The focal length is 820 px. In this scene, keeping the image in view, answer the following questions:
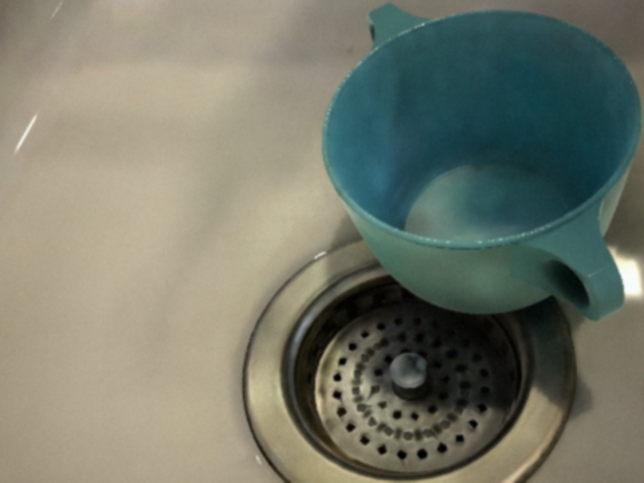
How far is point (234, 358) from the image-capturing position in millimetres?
300

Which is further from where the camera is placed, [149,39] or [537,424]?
[149,39]

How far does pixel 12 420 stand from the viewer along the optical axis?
295 millimetres

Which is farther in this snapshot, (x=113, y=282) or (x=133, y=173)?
(x=133, y=173)

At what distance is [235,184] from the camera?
13.79 inches

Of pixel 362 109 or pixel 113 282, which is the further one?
pixel 113 282

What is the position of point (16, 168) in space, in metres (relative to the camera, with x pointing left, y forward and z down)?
(0.141, 0.372, -0.034)

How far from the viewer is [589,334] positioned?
0.278 meters

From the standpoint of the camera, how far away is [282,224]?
0.334m

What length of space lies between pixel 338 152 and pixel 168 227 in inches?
3.83

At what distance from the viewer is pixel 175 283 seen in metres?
0.323

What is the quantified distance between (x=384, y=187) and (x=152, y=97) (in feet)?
0.456

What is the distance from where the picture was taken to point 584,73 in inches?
10.89

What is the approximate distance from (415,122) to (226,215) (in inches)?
3.46

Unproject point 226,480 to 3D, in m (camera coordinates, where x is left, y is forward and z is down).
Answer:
(0.032, 0.270, 0.080)

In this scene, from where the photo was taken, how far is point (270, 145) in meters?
0.361

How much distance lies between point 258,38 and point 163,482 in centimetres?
22.4
